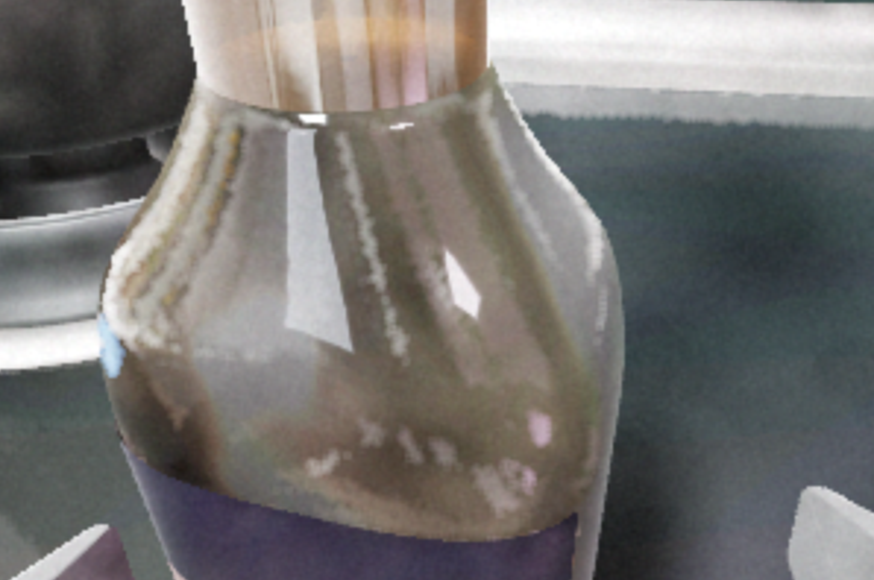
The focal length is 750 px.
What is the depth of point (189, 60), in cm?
22.4
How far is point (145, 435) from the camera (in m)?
0.090
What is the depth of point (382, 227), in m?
0.073
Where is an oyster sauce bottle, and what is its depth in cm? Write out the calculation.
Pixel: (397, 572)
Edges: (102, 275), (618, 275)
Size in pixels = 618 - 102 = 516 px
Real size ~ 5.9 cm
Distance from the camera = focal length * real size / size in pixels = 750 * 5.9 / 516 = 8.6 cm
